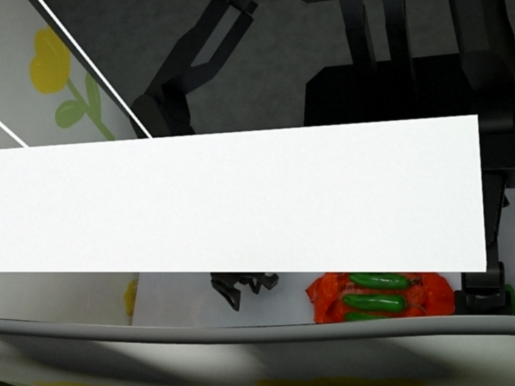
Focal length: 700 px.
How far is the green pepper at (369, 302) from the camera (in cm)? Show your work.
Real span ~ 14.9 cm
Edges: (343, 302), (415, 304)
Span in pixels = sqrt((415 - 343)**2 + (304 - 302)**2) = 72 px
Distance from the camera = focal length * real span / span in pixels = 700 * 14.9 / 72 = 144.9 cm
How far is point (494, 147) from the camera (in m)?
1.342
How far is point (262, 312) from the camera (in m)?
1.591
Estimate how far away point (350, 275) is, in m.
1.530
